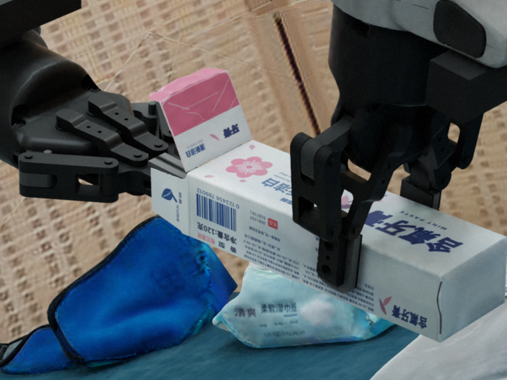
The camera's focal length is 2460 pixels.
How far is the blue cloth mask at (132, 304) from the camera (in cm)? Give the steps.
True span ≈ 17.9 cm
Edges: (42, 373), (209, 246)
Span in the image = √((209 - 42)² + (373 - 246)²) = 210 px
Distance from the camera = focal length × true span / span in the image = 2460 × 17.9 / 210 = 209.7 cm
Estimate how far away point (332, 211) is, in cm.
127.5
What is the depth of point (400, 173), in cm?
248.8
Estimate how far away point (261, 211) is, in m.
1.363
